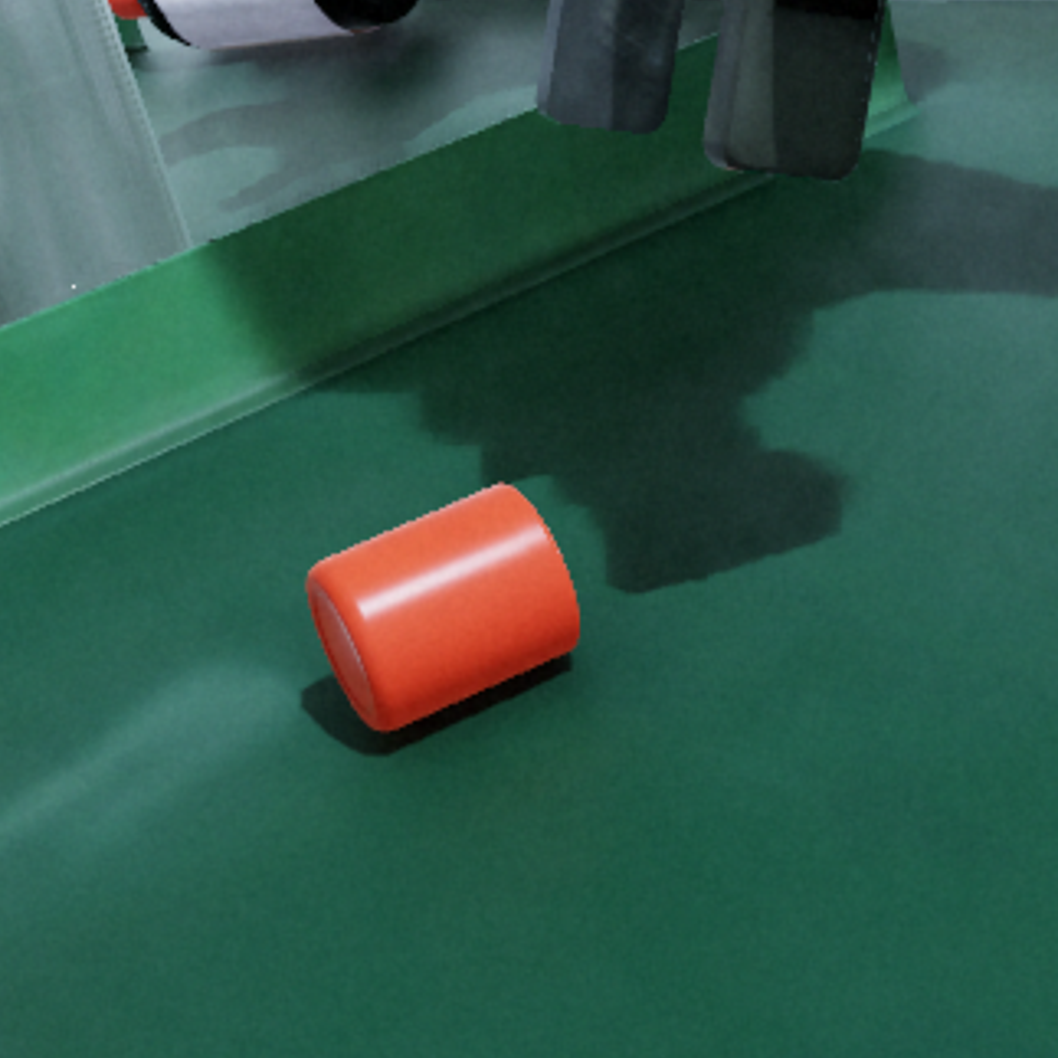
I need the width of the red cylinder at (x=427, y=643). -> 2.9 centimeters.
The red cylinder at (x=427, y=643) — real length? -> 4.2 centimeters.
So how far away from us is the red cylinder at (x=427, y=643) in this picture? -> 27.4 centimeters.
